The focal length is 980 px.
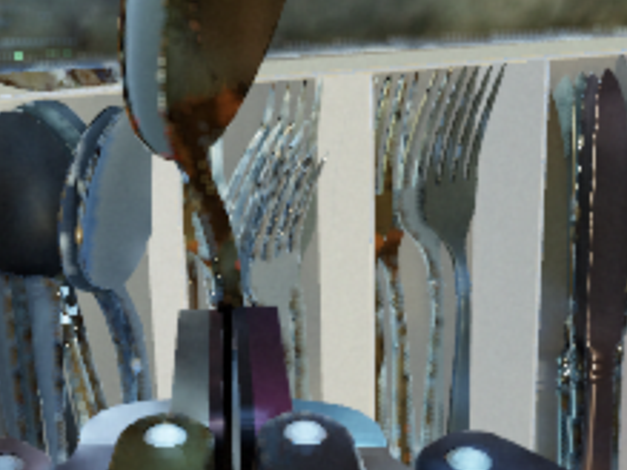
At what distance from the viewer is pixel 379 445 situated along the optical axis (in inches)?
5.04

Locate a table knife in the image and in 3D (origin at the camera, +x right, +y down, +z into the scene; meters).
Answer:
(599, 356), at (0.122, 0.052, 0.436)

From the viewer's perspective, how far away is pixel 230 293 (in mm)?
156

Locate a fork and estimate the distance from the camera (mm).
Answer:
(276, 288), 377 mm

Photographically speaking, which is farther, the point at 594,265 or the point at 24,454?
the point at 594,265

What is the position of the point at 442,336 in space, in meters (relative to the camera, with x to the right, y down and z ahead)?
(0.052, 0.042, 0.411)

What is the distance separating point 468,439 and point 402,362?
0.961 feet

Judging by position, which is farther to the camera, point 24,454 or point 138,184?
point 138,184

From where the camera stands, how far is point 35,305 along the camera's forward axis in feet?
1.083

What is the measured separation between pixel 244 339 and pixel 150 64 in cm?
4.3

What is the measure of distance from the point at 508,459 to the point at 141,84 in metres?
0.072

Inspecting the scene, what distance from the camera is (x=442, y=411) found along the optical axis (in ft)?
1.391

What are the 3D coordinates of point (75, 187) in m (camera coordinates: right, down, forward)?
(-0.080, -0.016, 0.325)

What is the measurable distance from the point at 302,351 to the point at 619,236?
146mm

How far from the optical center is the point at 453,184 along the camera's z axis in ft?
1.333

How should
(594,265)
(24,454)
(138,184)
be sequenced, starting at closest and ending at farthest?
(24,454) → (138,184) → (594,265)

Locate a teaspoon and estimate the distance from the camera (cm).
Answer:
(7, 342), 33.2 cm

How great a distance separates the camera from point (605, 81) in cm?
41.1

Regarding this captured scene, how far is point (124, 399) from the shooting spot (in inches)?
14.10

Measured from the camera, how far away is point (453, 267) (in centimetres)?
41.0
